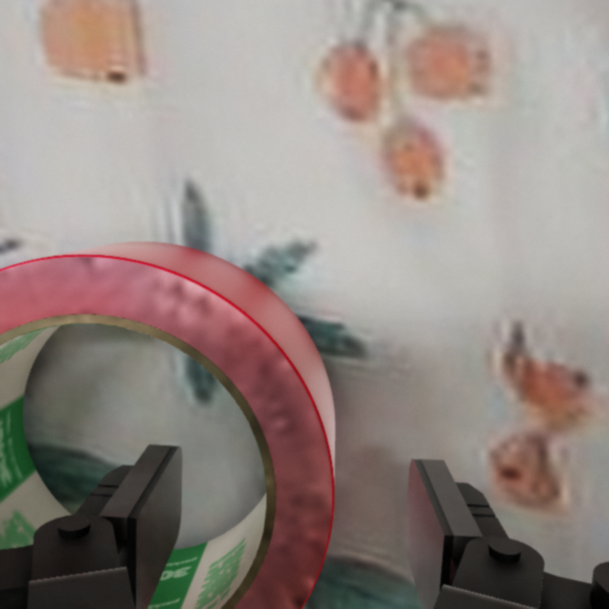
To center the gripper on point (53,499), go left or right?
left

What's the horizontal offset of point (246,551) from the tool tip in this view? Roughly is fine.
left: 1 centimetre

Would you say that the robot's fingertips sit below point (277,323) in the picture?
yes

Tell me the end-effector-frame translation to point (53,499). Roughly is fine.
left: 7 centimetres, down: 2 centimetres, forward: 4 centimetres

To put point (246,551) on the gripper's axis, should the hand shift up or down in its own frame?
down

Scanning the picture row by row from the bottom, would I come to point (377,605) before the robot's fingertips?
yes

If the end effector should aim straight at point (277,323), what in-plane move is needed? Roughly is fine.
left: 0 centimetres, up: 4 centimetres

